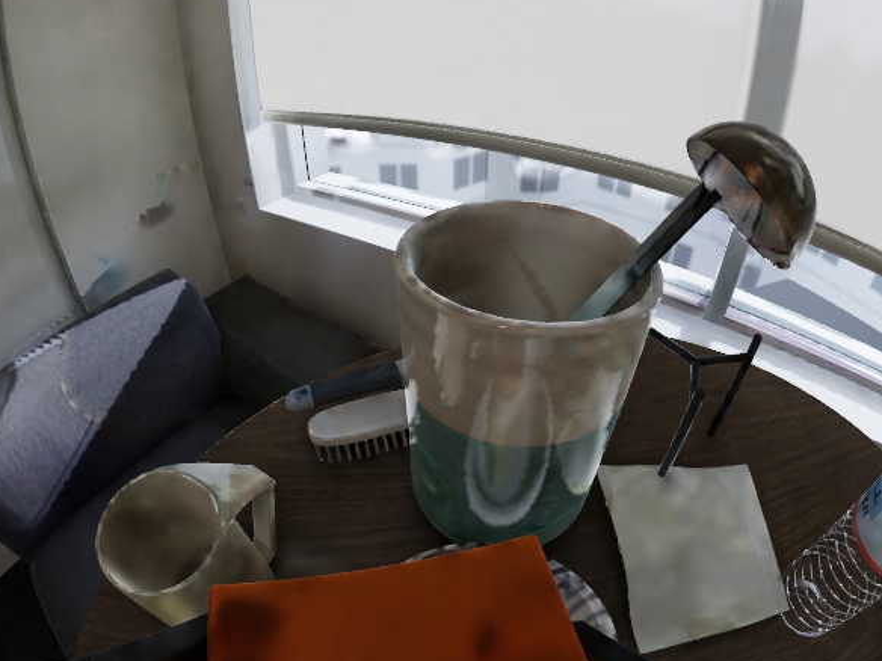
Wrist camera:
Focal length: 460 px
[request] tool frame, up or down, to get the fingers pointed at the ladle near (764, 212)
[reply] The gripper should go up.
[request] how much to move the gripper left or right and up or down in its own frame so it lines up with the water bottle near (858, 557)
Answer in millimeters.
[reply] You'd move 243 millimeters to the right and 63 millimeters down.
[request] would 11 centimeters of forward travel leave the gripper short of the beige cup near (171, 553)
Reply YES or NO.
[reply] YES
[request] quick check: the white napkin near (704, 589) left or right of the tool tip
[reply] That's right.
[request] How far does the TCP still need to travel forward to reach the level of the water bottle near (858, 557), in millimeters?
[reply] Approx. 89 millimeters.
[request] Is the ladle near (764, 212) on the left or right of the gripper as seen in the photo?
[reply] Right, that's it.
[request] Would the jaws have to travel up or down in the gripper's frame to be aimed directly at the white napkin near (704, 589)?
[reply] It's down.
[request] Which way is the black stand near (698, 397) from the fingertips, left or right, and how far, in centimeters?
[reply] 16.3 centimeters to the right, roughly.
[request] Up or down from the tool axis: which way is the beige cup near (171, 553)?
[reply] Go down.
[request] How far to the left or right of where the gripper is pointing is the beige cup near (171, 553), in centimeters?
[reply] Around 17.0 centimeters to the left.
